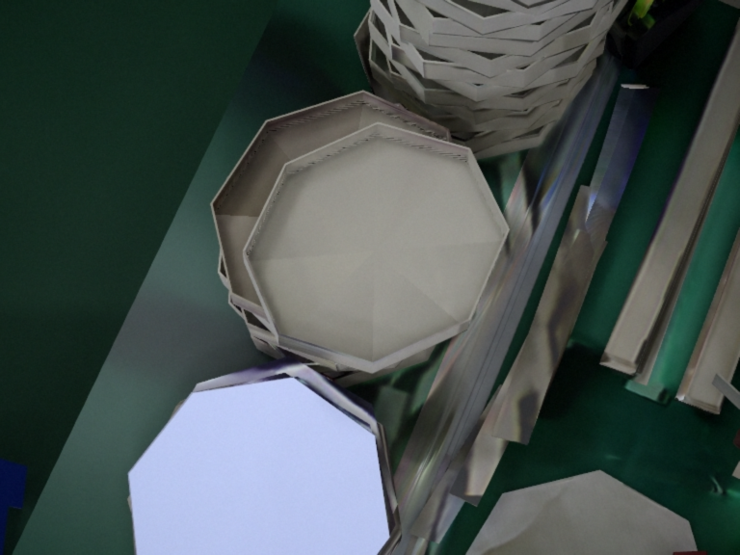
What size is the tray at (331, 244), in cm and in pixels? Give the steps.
True size ≈ 34.9 cm
Edge pixels: (259, 299), (493, 194)
Size in the image = √((493 − 259)² + (299 − 194)²) = 256 px
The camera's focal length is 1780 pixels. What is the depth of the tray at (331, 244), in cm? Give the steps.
Depth = focal length × true size / size in the image = 1780 × 34.9 / 256 = 242.7 cm
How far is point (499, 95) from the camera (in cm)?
249.8
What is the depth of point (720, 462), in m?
2.554
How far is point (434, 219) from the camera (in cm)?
244.2
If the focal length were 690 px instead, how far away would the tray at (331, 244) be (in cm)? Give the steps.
Depth = focal length × true size / size in the image = 690 × 34.9 / 256 = 94.1 cm
